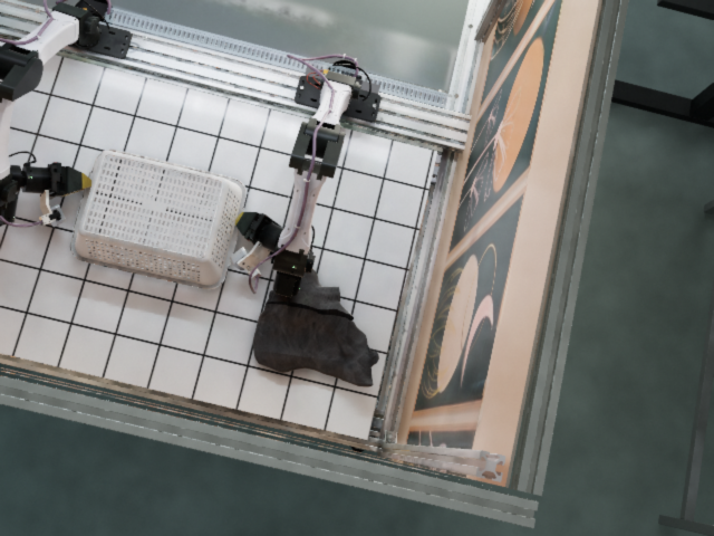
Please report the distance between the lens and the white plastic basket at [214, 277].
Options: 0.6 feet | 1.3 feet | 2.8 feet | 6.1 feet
6.1 feet

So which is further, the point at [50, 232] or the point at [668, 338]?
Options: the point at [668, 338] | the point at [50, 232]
the point at [668, 338]

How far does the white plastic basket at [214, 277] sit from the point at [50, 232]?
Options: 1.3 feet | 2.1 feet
1.3 feet

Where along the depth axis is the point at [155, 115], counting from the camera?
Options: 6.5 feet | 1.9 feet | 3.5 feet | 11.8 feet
6.5 feet

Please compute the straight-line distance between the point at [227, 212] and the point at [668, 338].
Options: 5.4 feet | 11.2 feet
5.4 feet

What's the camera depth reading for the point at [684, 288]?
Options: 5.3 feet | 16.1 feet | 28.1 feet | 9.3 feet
9.3 feet

